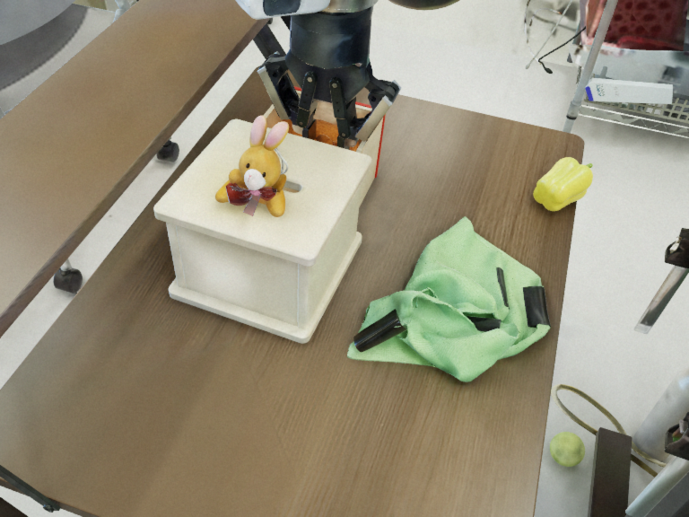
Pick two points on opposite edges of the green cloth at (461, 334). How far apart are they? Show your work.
Actual span ≈ 11.2 cm
Endpoints: (408, 282), (492, 365)
Span in pixels = √((492 - 408)² + (365 - 282)²) = 118 px
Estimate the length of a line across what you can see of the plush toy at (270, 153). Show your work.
Actual span ≈ 8.0 cm
Endpoints: (245, 213), (284, 121)
Span in pixels = √((284 - 245)² + (213 - 121)²) = 100 px
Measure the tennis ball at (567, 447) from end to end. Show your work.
Actual span ≈ 6.3 cm
Endpoints: (567, 431), (567, 466)
Span in pixels = 466 - 431 = 35 px
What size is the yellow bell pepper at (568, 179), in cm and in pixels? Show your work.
Actual span ≈ 6.2 cm
Endpoints: (543, 205), (584, 165)
Span in pixels = √((584 - 543)² + (205 - 165)²) = 57 px
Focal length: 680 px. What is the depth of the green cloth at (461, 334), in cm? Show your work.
Depth = focal length × actual span / span in pixels = 680 × 11.2 / 118 = 64.5 cm
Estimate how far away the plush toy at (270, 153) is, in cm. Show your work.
Depth = focal length × actual span / span in pixels = 680 × 8.0 / 100 = 54.4 cm
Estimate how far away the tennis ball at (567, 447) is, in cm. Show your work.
Depth = focal length × actual span / span in pixels = 680 × 6.3 / 35 = 122.4 cm
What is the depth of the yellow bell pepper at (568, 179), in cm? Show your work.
Depth = focal length × actual span / span in pixels = 680 × 6.2 / 57 = 74.0 cm
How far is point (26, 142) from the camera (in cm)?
60.4
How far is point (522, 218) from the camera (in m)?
0.756
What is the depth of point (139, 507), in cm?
51.4
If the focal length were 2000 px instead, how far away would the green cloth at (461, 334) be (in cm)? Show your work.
Depth = focal length × actual span / span in pixels = 2000 × 11.2 / 118 = 189.8 cm
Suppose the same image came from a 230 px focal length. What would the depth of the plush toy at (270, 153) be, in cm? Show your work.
Depth = focal length × actual span / span in pixels = 230 × 8.0 / 100 = 18.4 cm
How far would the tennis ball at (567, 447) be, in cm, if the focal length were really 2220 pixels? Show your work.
Depth = focal length × actual span / span in pixels = 2220 × 6.3 / 35 = 399.6 cm
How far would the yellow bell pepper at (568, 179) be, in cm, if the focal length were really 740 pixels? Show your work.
Depth = focal length × actual span / span in pixels = 740 × 6.2 / 57 = 80.5 cm
